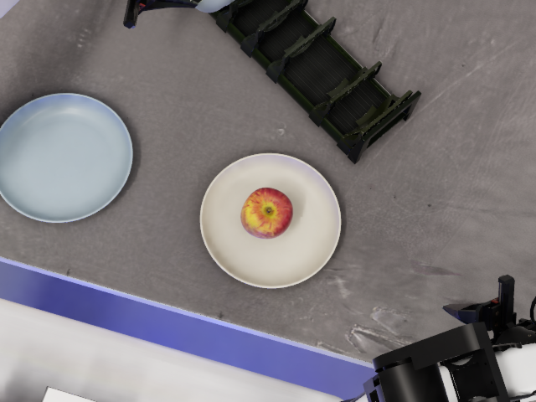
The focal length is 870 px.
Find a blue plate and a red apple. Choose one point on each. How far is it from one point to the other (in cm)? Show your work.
Blue plate: pixel (73, 180), depth ≈ 123.2 cm
Red apple: pixel (270, 204), depth ≈ 117.3 cm
Offset across the image ≈ 28.1 cm
Depth offset = 123.2 − 117.3 = 5.9 cm
Total distance = √(offset across the image² + depth offset²) = √(28.1² + 5.9²) = 28.7 cm
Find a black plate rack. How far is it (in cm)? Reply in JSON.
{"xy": [284, 33], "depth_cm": 132.7}
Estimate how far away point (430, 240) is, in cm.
123.4
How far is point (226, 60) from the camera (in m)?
1.315
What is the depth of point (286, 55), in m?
1.235
